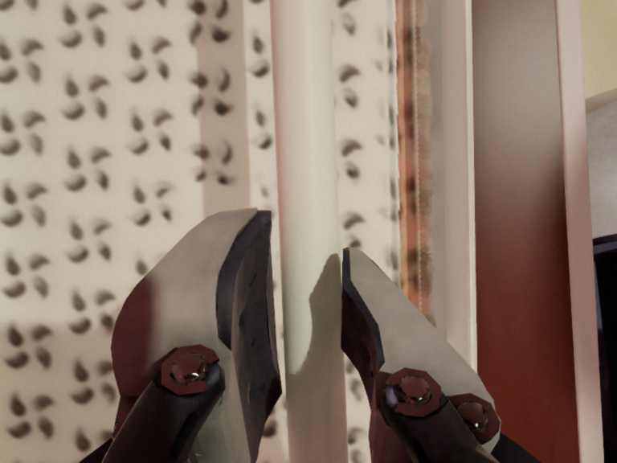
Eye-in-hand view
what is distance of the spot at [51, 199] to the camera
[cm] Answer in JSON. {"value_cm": 19.0}
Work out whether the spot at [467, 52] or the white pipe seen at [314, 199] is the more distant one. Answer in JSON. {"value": "spot at [467, 52]"}
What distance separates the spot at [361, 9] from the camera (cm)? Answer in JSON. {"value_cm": 18.5}
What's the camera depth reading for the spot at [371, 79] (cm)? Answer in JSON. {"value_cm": 18.6}
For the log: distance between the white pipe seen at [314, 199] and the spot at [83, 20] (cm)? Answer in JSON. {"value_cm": 12.9}
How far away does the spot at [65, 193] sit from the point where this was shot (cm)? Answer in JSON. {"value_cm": 19.0}
